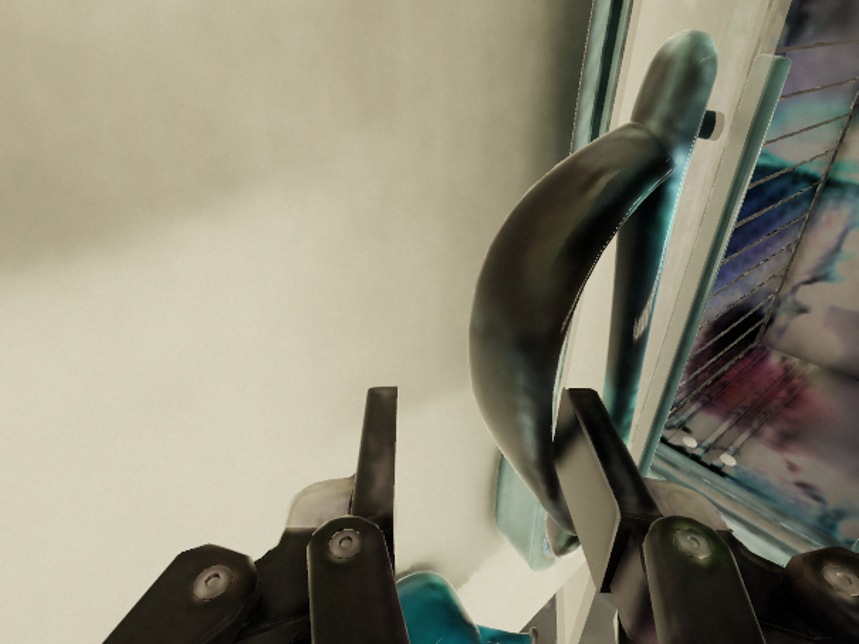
To get my fingers lined up with the point at (178, 387), which way and how far do I move sideways?
left by 0.099 metres

Left or right: which way must the jaws travel to line up with the point at (33, 312)?
left

does the gripper need to shift left to line up with the point at (264, 231)
Write 1 for yes and 0 for no.
1

Tell me the distance from the viewpoint to the point at (33, 312).
0.149 metres

In the picture from the camera on the wrist, what's the up/down difference between the point at (264, 231) and the gripper's direction line?
up by 0.016 metres

Measure how far the point at (33, 312) sits above or below the gripper's centerline in the wrist view.
up by 0.009 metres

